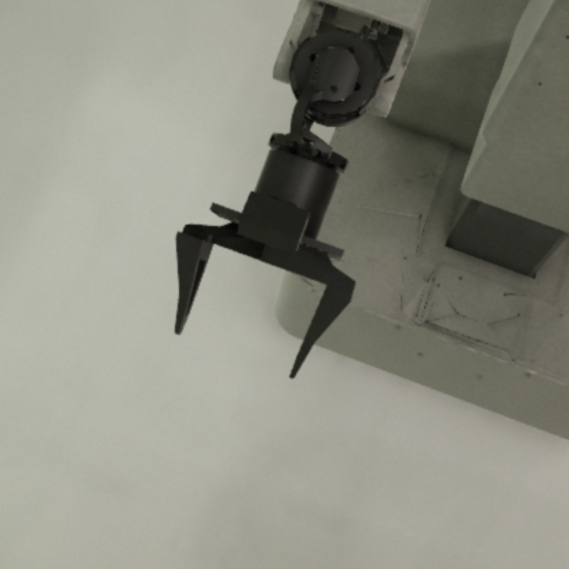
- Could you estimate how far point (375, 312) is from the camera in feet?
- 4 ft.
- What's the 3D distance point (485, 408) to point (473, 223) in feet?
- 1 ft.
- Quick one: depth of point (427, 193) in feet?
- 5 ft.
